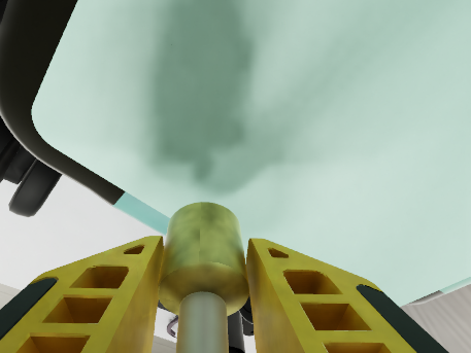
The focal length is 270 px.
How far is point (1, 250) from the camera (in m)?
0.333
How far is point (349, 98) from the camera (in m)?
0.109
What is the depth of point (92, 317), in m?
0.063
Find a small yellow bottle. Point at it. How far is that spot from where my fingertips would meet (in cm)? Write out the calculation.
Where the fingertips would meet: at (204, 247), depth ≈ 9.5 cm
Small yellow bottle: at (211, 268), depth ≈ 7.9 cm
Ahead = object depth - fingertip depth = 7.9 - 9.5 = -1.6 cm
Right of the fingertips ≈ 0.2 cm
Down from the fingertips ≈ 0.1 cm
Straight-line distance = sqrt(ahead^2 + right^2 + down^2) = sqrt((-1.6)^2 + 0.2^2 + 0.1^2) = 1.6 cm
